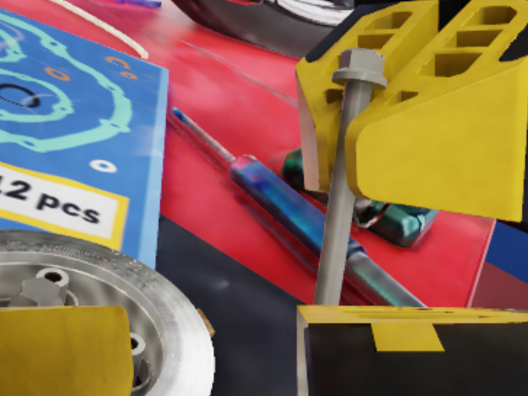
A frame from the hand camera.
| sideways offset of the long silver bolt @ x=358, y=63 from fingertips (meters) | 0.025 to the right |
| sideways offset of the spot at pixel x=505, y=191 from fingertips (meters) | 0.057 to the right |
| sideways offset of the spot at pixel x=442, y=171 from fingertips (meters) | 0.043 to the right |
